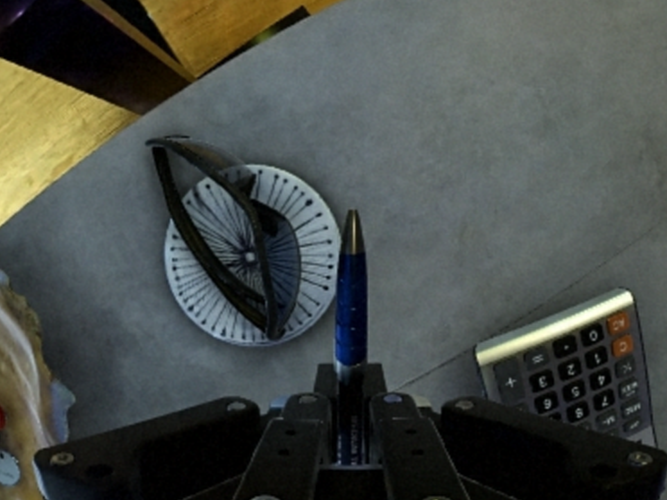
In the gripper's frame, what is the left/right and up/down move toward the sunglasses at (264, 217)? Answer in a sentence.
Answer:
Shift 4.3 cm to the left and 6.3 cm up.
Guess how far the sunglasses at (264, 217) is from the lens. Tell me briefly.
Answer:
Around 23.1 cm.
